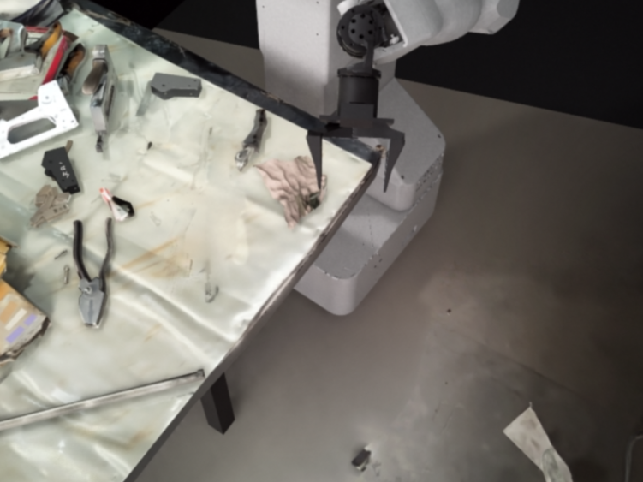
Tell me if the white stapler at pixel (56, 113) is beyond 100 cm from the camera. Yes or no?
Yes
Point (0, 322) or the pink cloth rag at pixel (302, 172): which one is nearer the camera?
Point (0, 322)
Who is nearer to the camera, the dark handled pliers at pixel (89, 299) or the grey metal side plate at pixel (173, 89)?
The dark handled pliers
How far back from the lens is point (358, 258) in cm?
194 cm
What's the depth of point (9, 144) in this frame in cm?
137 cm
please estimate depth for point (262, 42)
Give it in cm.
160 cm
